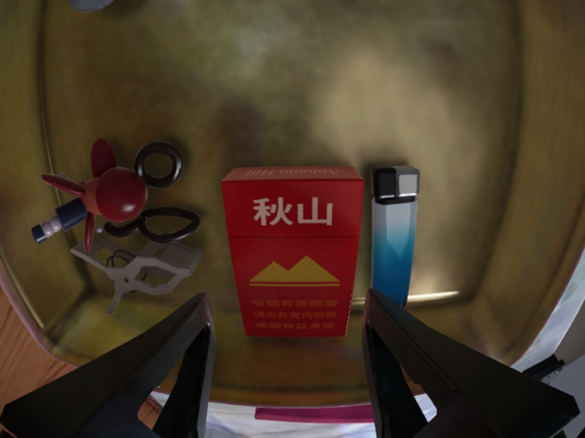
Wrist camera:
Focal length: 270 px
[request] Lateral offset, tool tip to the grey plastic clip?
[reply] Left 5.8 cm
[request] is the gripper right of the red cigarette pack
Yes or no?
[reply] No
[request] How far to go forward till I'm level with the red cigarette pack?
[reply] About 2.1 cm
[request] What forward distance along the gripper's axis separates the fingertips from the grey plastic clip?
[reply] About 3.5 cm
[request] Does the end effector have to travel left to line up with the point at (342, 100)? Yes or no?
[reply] No
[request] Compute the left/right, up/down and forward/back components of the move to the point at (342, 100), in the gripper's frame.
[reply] Right 2.5 cm / up 7.1 cm / forward 4.6 cm
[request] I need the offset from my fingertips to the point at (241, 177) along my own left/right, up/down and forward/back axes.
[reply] Left 1.7 cm / up 4.1 cm / forward 2.9 cm
